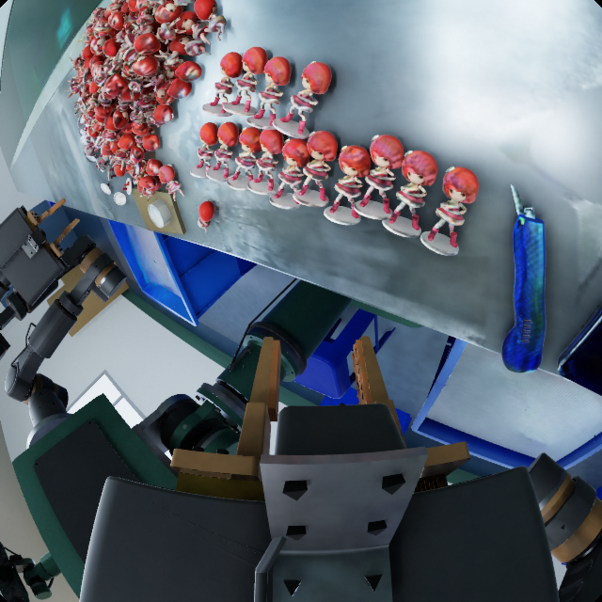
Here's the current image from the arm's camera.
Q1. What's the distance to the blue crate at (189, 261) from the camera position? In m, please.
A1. Approximately 0.958 m.

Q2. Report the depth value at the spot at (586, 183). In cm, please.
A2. Approximately 9.1 cm.

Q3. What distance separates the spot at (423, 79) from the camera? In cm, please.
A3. Approximately 11.3 cm.

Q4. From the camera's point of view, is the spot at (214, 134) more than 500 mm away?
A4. No.

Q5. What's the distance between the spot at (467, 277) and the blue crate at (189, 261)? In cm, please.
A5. Approximately 93.9 cm.

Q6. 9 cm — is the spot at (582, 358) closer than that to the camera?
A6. No.

